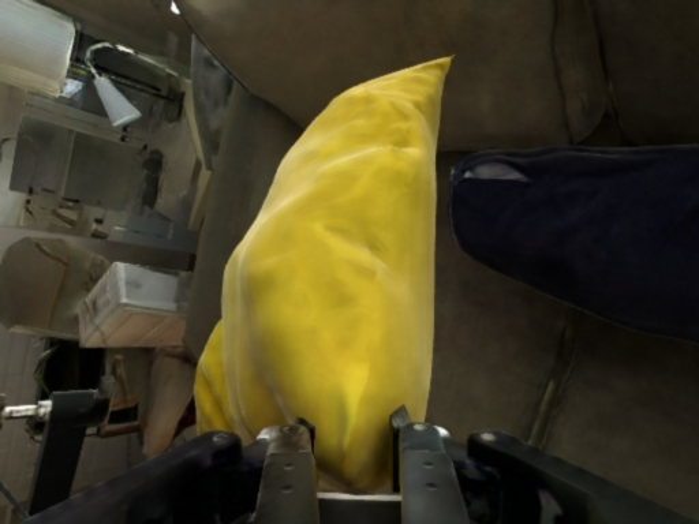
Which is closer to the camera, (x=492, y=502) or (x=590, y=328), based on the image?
(x=492, y=502)

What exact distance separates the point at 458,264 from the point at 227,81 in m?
0.702

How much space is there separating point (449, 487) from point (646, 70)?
0.505m

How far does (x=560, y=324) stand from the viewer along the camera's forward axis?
0.666 meters

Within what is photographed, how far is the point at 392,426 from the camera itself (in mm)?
128

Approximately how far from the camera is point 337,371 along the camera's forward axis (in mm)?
132

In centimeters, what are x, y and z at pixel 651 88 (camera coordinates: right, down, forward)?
(32.5, -18.7, 42.9)

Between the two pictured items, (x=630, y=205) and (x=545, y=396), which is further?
(x=545, y=396)

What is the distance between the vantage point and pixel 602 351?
56.3 centimetres

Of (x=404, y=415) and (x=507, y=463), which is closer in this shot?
(x=507, y=463)

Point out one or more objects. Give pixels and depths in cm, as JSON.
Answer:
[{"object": "yellow pillow", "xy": [299, 336], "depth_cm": 14.8}, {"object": "navy bolster pillow", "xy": [625, 261], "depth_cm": 40.0}]

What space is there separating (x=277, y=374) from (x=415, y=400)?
0.195 ft

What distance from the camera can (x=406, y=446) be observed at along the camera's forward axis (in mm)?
107

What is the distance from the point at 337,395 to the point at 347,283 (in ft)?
0.162

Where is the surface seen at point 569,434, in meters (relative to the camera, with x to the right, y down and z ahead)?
(0.320, 0.251, 0.580)

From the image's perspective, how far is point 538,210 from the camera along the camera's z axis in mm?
481

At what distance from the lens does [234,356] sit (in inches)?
8.80

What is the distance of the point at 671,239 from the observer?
0.376 metres
